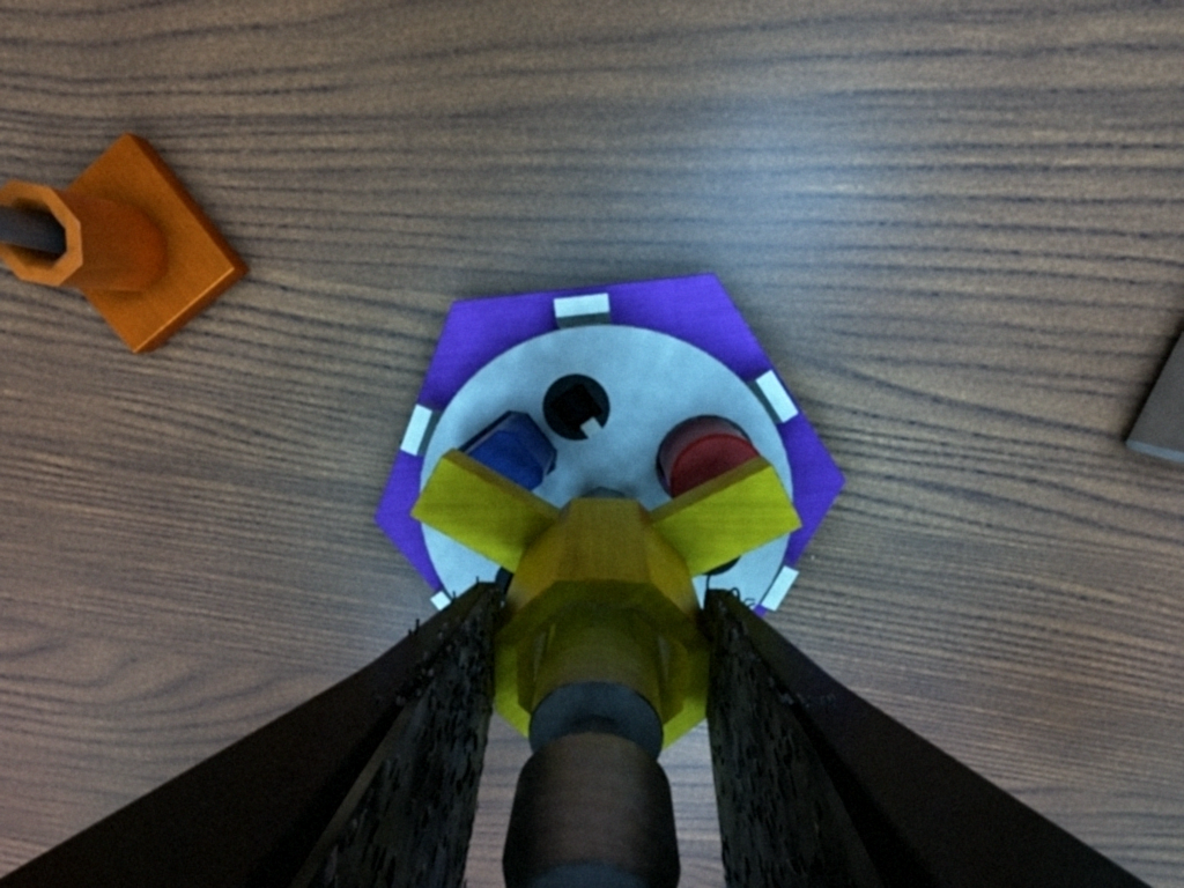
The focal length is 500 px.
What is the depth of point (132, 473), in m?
0.193
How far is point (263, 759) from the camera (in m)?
0.044
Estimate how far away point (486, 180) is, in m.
0.164
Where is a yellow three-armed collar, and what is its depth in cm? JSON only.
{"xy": [601, 535], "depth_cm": 9.6}
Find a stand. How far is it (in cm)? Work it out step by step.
Location: (139, 242)
Edges: (57, 286), (181, 183)
Apparent size = sqrt((181 - 57)^2 + (286 - 183)^2) = 161 px
Real size: about 4.9 cm
Depth = focal length * real size / apparent size = 500 * 4.9 / 161 = 15.2 cm
